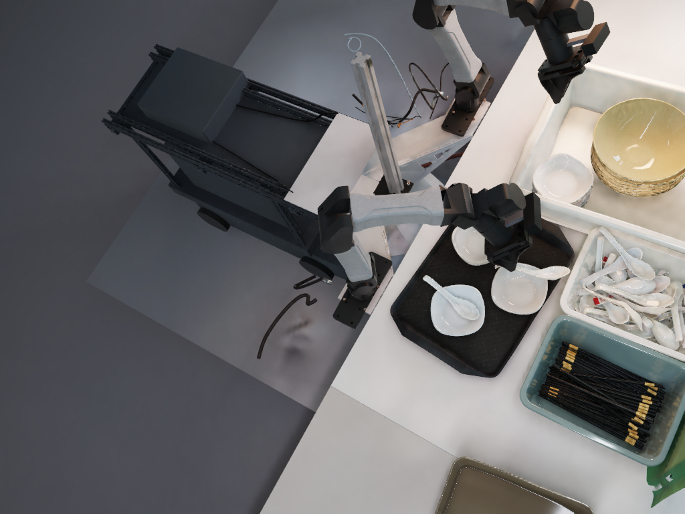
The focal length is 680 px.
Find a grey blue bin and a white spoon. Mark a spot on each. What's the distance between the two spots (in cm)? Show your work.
Grey blue bin: pixel (663, 375), depth ≈ 147.2 cm
White spoon: pixel (550, 272), depth ≈ 153.0 cm
Difference in the image plane ≈ 31.5 cm
Depth difference = 153.0 - 147.2 = 5.8 cm
Straight-line distance = √(difference in the image plane² + depth difference²) = √(31.5² + 5.8²) = 32.0 cm
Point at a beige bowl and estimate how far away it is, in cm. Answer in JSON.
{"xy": [655, 131], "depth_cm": 162.4}
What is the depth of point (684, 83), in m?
1.775
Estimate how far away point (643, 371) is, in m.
1.501
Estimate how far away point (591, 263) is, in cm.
162.0
